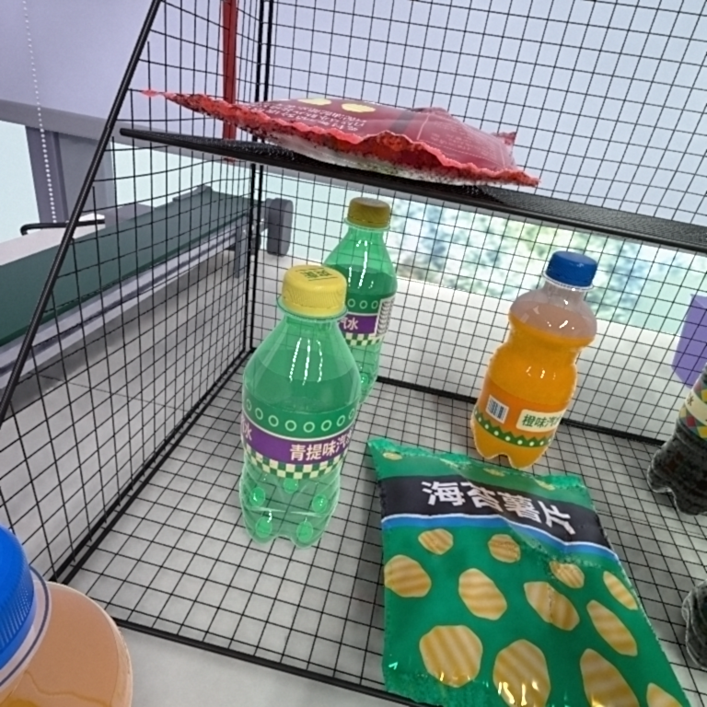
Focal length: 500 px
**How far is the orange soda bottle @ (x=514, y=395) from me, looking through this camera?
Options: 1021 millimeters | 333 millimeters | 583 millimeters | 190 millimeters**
333 millimeters

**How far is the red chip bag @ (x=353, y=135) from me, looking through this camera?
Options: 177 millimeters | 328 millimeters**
177 millimeters

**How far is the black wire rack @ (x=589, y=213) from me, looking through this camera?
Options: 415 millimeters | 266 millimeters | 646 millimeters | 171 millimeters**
266 millimeters

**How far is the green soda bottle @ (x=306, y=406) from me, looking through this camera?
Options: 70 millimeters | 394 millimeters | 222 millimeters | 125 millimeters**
222 millimeters

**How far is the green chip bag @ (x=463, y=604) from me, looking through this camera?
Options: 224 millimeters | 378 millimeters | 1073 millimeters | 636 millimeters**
224 millimeters

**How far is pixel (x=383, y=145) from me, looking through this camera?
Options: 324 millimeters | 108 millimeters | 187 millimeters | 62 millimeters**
187 millimeters

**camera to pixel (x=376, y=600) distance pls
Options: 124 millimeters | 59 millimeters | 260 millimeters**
260 millimeters

